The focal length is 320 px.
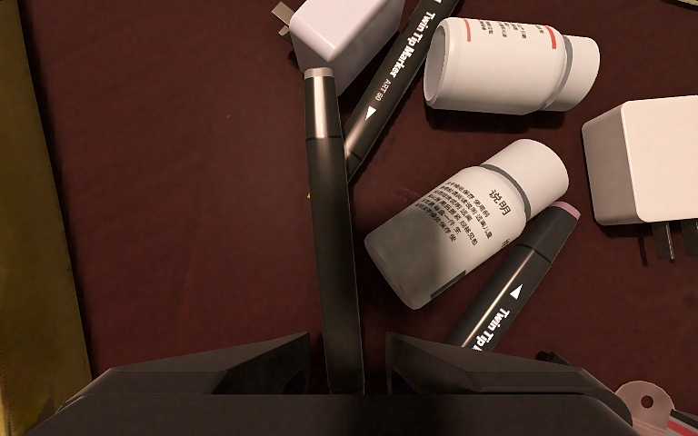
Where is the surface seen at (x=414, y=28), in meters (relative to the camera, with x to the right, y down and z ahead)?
(0.028, -0.082, 0.137)

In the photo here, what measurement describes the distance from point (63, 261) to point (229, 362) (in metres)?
0.136

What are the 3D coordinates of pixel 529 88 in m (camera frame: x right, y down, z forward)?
(0.070, -0.050, 0.123)

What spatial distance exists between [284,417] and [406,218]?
0.089 meters

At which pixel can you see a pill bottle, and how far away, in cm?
(497, 200), 11.3 cm

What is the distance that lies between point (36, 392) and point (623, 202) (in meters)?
0.234

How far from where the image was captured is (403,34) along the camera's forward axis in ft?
0.451

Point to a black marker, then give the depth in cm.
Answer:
[339,317], 11.8 cm

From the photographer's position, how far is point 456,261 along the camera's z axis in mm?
112

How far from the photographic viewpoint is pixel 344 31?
11.4 cm

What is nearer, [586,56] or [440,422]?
[440,422]

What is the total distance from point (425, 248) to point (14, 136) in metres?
0.170

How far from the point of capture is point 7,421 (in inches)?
4.03

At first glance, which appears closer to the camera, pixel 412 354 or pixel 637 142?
pixel 412 354

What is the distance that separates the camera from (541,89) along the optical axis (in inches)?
4.84

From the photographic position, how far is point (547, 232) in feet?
0.427

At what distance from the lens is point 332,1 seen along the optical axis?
0.115 meters

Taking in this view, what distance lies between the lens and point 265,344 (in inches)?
2.95
